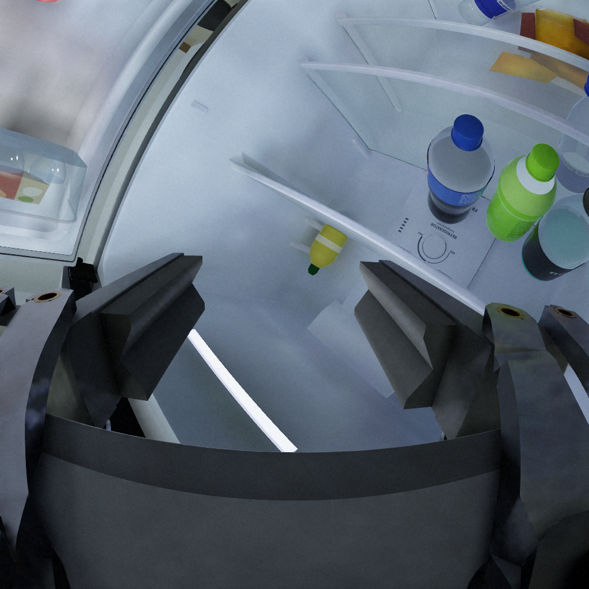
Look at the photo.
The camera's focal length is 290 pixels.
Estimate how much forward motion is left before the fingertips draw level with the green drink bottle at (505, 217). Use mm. 189 millimetres
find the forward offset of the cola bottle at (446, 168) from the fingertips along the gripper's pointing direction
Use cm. 19.0 centimetres
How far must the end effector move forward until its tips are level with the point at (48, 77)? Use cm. 14.0 centimetres
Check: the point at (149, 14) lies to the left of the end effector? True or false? true
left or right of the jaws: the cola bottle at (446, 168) right
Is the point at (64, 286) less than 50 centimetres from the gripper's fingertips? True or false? true
